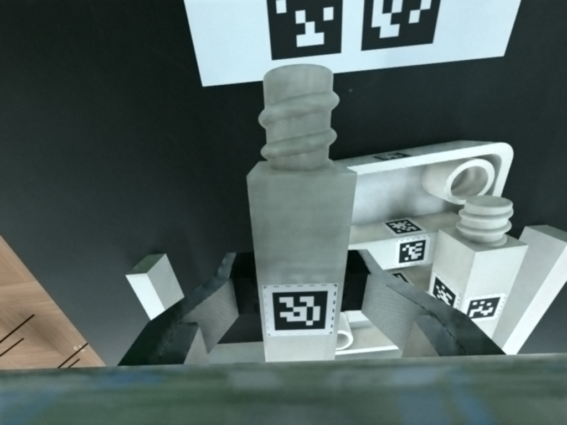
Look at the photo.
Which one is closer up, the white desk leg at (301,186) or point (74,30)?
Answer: the white desk leg at (301,186)
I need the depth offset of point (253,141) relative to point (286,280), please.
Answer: 9 centimeters
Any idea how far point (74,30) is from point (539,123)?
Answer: 34 centimeters
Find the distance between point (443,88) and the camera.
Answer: 14 centimeters
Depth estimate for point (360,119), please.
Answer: 14 centimeters
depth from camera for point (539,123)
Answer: 14 centimeters
